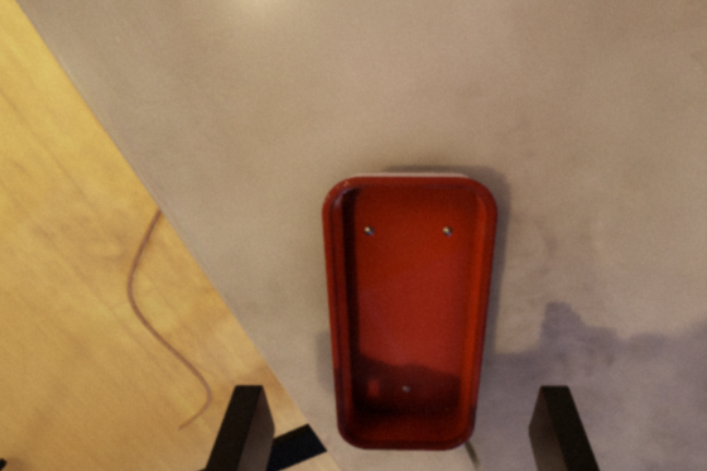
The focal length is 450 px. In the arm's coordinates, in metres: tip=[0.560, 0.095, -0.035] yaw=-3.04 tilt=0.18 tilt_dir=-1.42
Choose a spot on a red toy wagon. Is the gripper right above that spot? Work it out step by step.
Red toy wagon: at (400, 321)
Where the gripper would land: (402, 325)
Gap right in the picture ≈ -0.001 m
Gap up in the picture ≈ 0.002 m
Picture right, in the arm's axes = (cos(yaw), sin(yaw)) = (cos(-3.04), sin(-3.04)) = (-0.995, -0.101)
Picture up, in the arm's axes = (-sin(yaw), cos(yaw)) = (0.101, -0.995)
Move = gap right × picture right + gap up × picture up = -0.001 × (-0.995, -0.101) + 0.002 × (0.101, -0.995) = (0.001, -0.002) m
Target = tip + move = (0.560, 0.095) + (0.001, -0.002) = (0.561, 0.093) m
Length of the move = √(0.001² + (-0.002)²) = 0.002 m
Lined up (within 0.02 m)? 0.002 < 0.02, so yes
